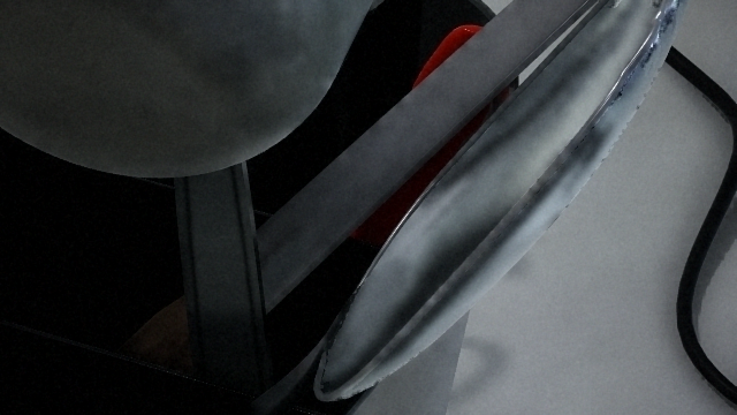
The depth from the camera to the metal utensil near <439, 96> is 48 centimetres.
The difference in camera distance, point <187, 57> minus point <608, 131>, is -6 centimetres.
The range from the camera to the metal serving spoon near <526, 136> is 42 centimetres.
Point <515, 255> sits 37 centimetres from the camera.
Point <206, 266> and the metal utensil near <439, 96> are 8 centimetres apart.
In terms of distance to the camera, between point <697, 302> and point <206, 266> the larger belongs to point <697, 302>.
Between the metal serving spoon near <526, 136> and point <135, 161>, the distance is 12 centimetres.
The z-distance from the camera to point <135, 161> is 32 centimetres.
